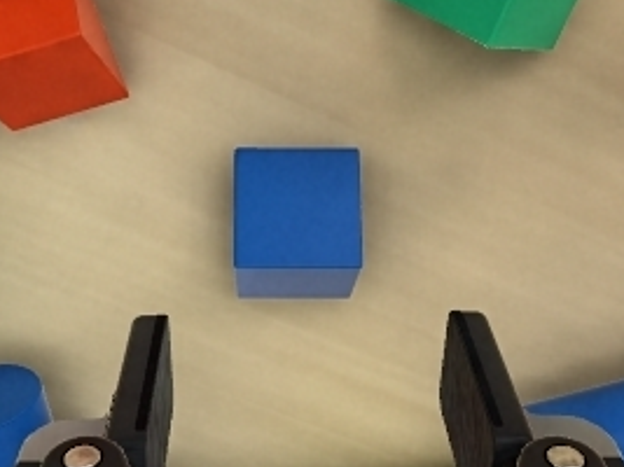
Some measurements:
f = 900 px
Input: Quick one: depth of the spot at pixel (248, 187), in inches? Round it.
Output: 8in
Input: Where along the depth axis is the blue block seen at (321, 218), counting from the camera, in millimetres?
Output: 206mm
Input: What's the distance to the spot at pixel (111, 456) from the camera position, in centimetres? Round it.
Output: 12cm
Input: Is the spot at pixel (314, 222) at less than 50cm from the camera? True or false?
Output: true
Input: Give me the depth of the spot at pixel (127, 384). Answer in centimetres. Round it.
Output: 14cm
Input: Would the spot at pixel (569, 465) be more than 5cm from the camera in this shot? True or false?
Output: true
